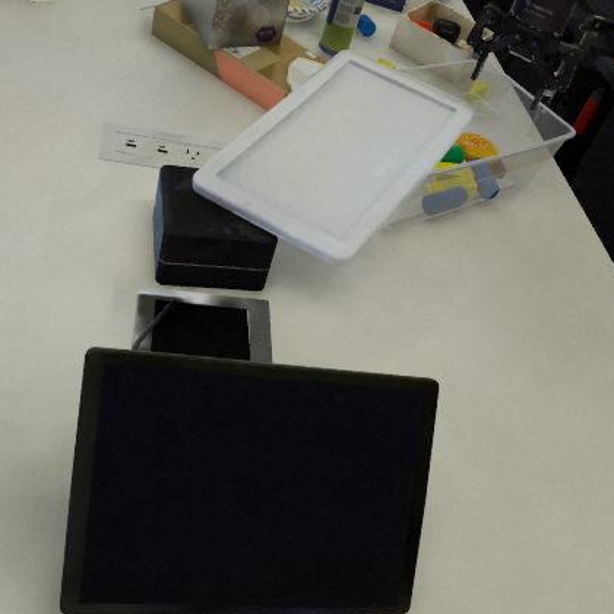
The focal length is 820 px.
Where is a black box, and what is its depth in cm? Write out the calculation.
Location: (192, 231)
Opposite edges: (153, 224), (267, 231)
Span in pixels = sqrt((267 - 153)^2 + (231 - 224)^2) = 114 px
Physical span ≈ 12.4 cm
Depth = focal length * physical span / span in pixels = 820 * 12.4 / 114 = 89.2 cm
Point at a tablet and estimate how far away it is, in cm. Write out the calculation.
Location: (268, 553)
Opposite edges: (68, 509), (419, 543)
Span in pixels = sqrt((419 - 68)^2 + (543 - 509)^2) = 353 px
Physical span ≈ 25.4 cm
Depth = focal length * physical span / span in pixels = 820 * 25.4 / 353 = 59.0 cm
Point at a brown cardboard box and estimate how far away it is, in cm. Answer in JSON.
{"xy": [262, 85], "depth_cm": 114.2}
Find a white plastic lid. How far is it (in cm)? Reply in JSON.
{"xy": [320, 136], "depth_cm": 95.5}
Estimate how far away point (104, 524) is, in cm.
55.0
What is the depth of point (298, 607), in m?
0.603
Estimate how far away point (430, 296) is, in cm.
97.8
